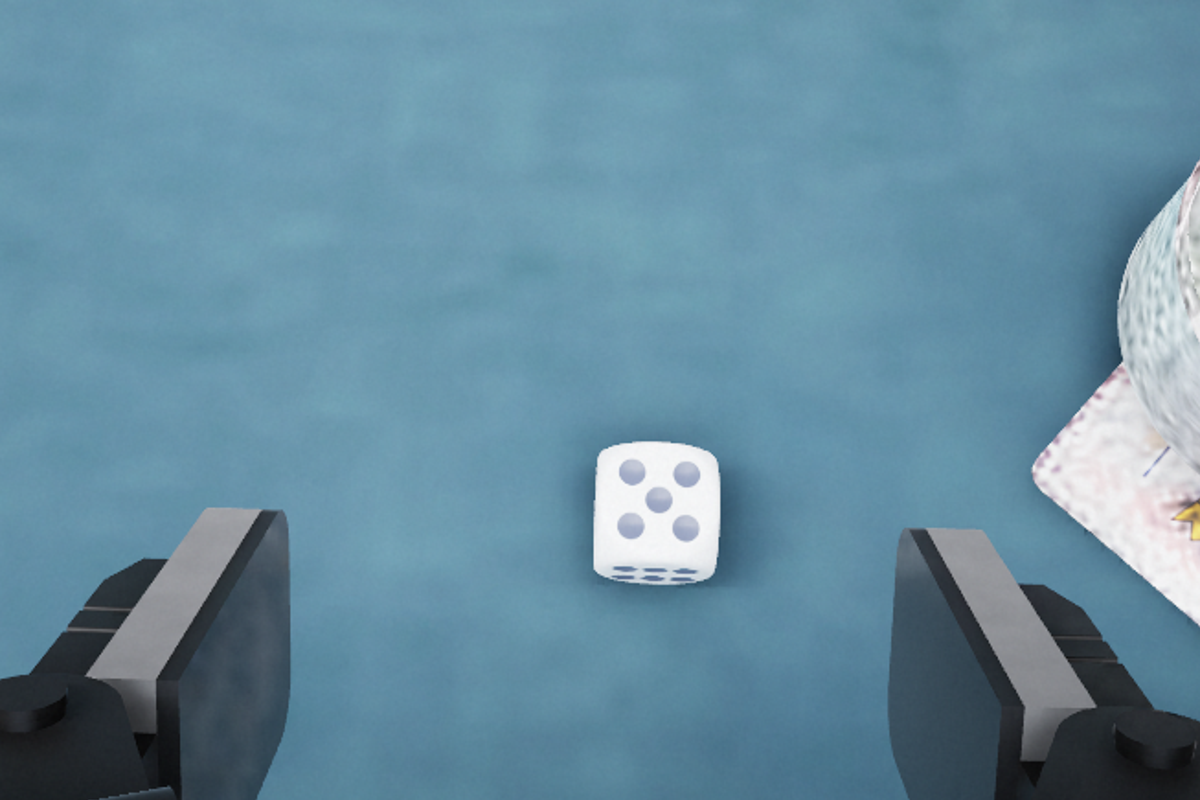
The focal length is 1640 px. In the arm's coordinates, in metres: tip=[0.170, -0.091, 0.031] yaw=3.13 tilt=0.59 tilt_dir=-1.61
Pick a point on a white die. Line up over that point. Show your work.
White die: pixel (658, 495)
Spot straight below the gripper: (575, 735)
Gap right in the image ~ 0.011 m
Gap up in the image ~ 0.031 m
Image right, in the arm's axes = (cos(yaw), sin(yaw)) = (cos(3.13), sin(3.13)) = (-1.000, 0.012)
Image up, in the arm's axes = (-sin(yaw), cos(yaw)) = (-0.012, -1.000)
Move = gap right * image right + gap up * image up = 0.011 * (-1.000, 0.012) + 0.031 * (-0.012, -1.000) = (-0.011, -0.031) m
Target = tip + move = (0.170, -0.091) + (-0.011, -0.031) = (0.159, -0.122) m
Distance to move = sqrt((-0.011)**2 + (-0.031)**2) = 0.033 m
Lined up to begin with (within 0.02 m)? 0.033 >= 0.02, so no
